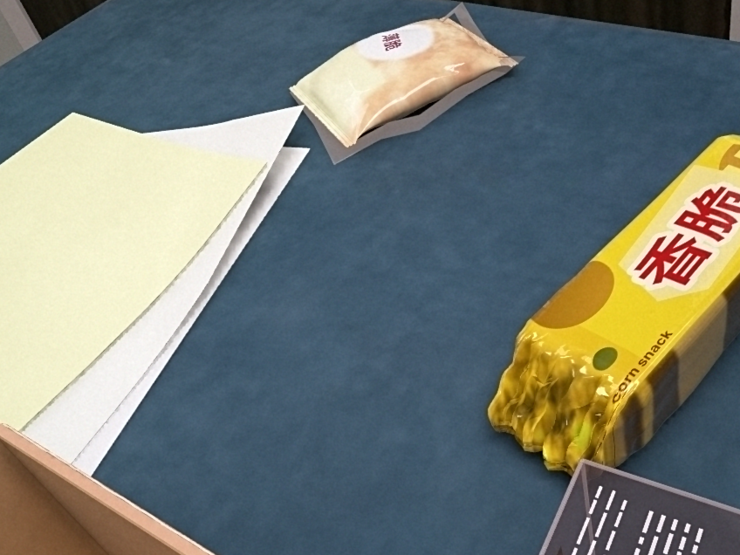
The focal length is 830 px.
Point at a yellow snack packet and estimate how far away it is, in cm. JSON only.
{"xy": [723, 217], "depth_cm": 36.4}
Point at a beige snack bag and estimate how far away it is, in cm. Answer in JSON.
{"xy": [347, 94], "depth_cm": 52.6}
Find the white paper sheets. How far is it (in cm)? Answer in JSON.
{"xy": [88, 421], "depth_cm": 39.3}
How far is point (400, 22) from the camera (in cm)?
63.6
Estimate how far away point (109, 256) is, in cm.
47.9
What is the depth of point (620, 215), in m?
0.44
